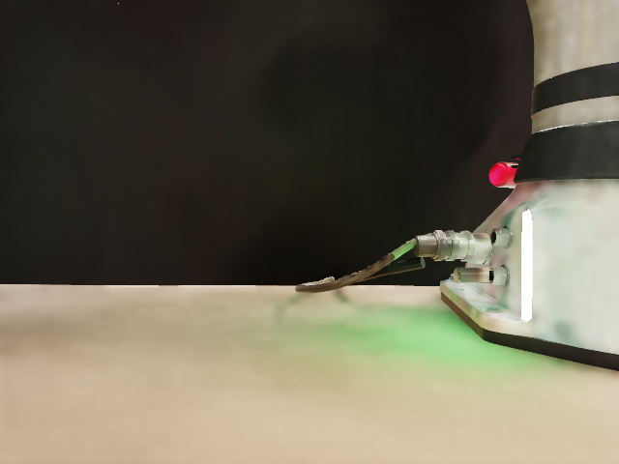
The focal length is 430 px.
**Question:** How far off is the spot at [60, 24] from whoever took this picture?
(A) 75 cm
(B) 42 cm
(C) 135 cm
**Answer:** (B) 42 cm

**Question:** Quick one: depth of the spot at [566, 178]?
(A) 28 cm
(B) 16 cm
**Answer:** (A) 28 cm

**Question:** How much is the distance from the spot at [566, 178] to the spot at [563, 104]?
(A) 5 cm
(B) 3 cm
**Answer:** (A) 5 cm

**Question:** Figure out the depth difference between the spot at [191, 254] and the closer spot at [538, 144]
(A) 15 cm
(B) 53 cm
(C) 98 cm
(D) 29 cm
**Answer:** (A) 15 cm

